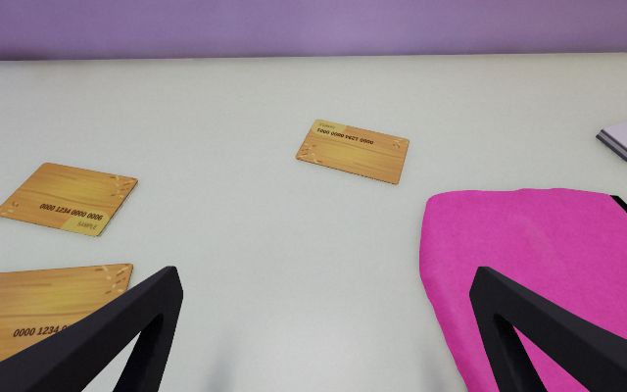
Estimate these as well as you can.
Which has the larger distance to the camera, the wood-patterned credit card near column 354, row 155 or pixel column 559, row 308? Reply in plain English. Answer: Of the pair the wood-patterned credit card near column 354, row 155 and pixel column 559, row 308, the one farther out is the wood-patterned credit card near column 354, row 155.
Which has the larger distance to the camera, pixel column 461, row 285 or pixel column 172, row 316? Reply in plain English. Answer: Of the pair pixel column 461, row 285 and pixel column 172, row 316, the one farther out is pixel column 461, row 285.
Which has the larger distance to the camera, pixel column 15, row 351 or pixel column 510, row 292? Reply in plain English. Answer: Of the pair pixel column 15, row 351 and pixel column 510, row 292, the one farther out is pixel column 15, row 351.
